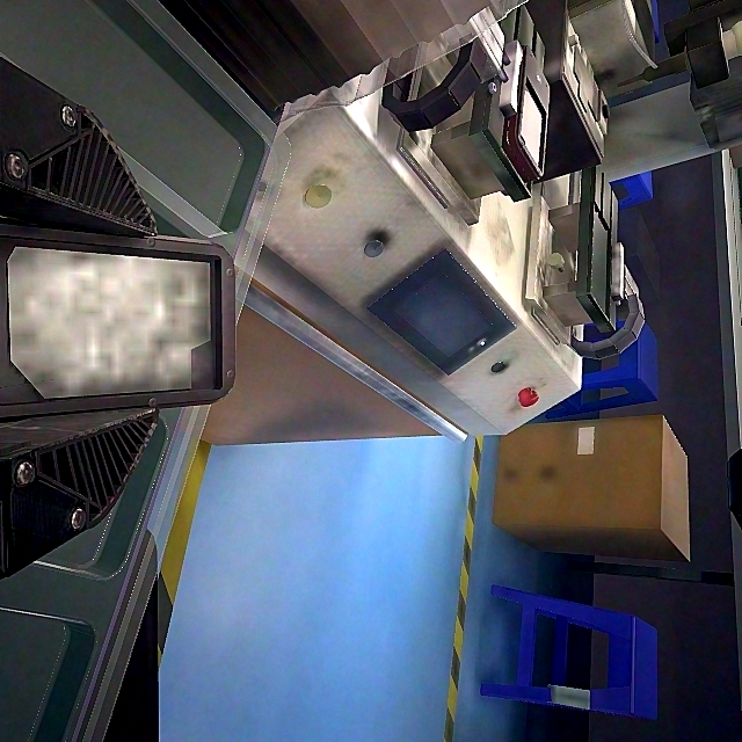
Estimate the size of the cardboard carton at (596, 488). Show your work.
True size ≈ 64.9 cm
Opposite edges: (495, 488), (688, 488)
Apparent size = 688 − 495 = 193 px
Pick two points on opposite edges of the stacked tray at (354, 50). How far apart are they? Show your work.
True size ≈ 1.9 cm
Opposite edges: (329, 51), (359, 28)
Apparent size = √((359 − 329)² + (51 − 28)²) = 38 px
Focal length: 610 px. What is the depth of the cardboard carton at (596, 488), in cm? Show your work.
Depth = focal length × true size / apparent size = 610 × 64.9 / 193 = 205.1 cm
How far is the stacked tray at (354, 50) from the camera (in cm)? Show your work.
Depth = focal length × true size / apparent size = 610 × 1.9 / 38 = 30.5 cm
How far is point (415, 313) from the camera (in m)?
0.606
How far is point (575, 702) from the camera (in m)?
1.762
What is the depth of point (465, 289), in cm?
60.1
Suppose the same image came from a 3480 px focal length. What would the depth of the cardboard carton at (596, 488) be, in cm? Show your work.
Depth = focal length × true size / apparent size = 3480 × 64.9 / 193 = 1170.2 cm
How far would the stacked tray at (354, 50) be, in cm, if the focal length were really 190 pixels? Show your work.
Depth = focal length × true size / apparent size = 190 × 1.9 / 38 = 9.5 cm
